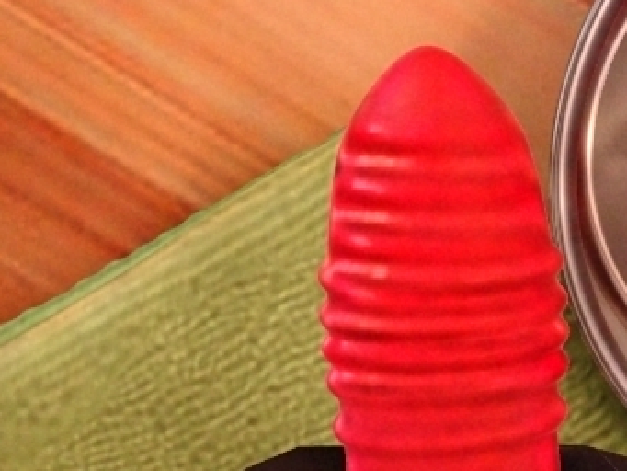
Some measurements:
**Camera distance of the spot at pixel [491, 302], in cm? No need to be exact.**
Somewhere near 8 cm.

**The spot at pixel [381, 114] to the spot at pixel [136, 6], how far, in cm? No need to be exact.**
It's about 7 cm.

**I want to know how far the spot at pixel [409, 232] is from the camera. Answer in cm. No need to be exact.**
8 cm, roughly.

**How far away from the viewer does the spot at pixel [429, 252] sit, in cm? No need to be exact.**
Somewhere near 8 cm.

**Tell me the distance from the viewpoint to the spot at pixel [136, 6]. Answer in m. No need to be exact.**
About 0.14 m from the camera.

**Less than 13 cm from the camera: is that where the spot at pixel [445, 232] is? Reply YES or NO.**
YES.

